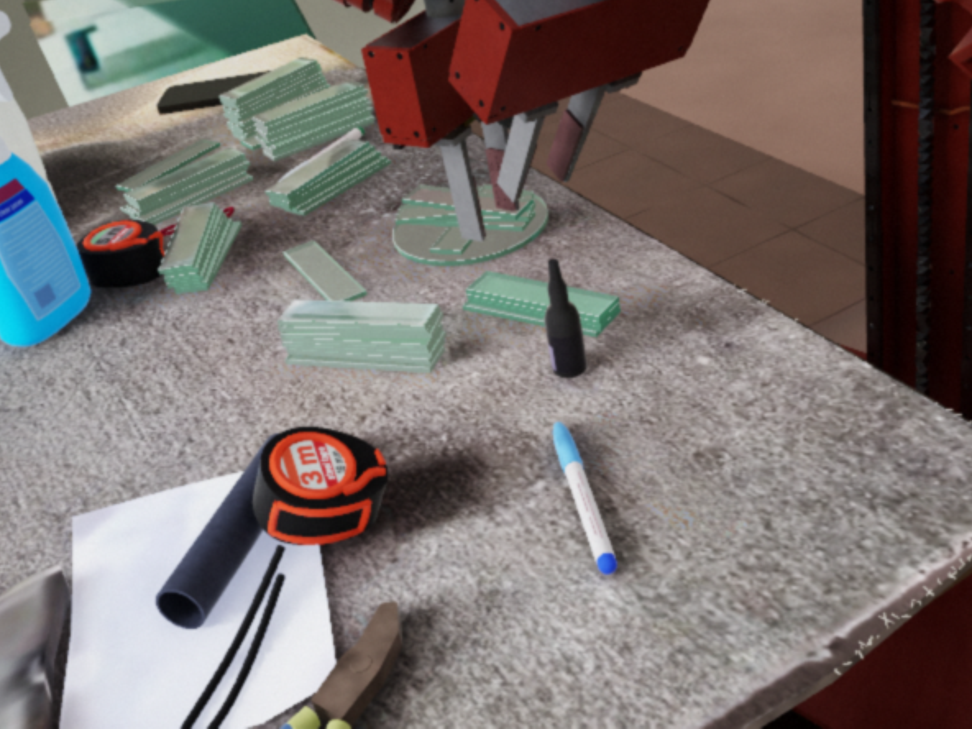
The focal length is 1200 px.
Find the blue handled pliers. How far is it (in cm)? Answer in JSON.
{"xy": [329, 703], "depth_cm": 61.0}
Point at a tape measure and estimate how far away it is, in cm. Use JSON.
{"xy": [324, 506], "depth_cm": 69.8}
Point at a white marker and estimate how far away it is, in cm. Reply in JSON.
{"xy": [595, 522], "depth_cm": 69.6}
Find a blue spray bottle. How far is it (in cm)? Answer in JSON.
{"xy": [7, 220], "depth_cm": 95.8}
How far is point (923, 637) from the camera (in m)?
1.241
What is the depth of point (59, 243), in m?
1.010
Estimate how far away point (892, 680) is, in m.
1.201
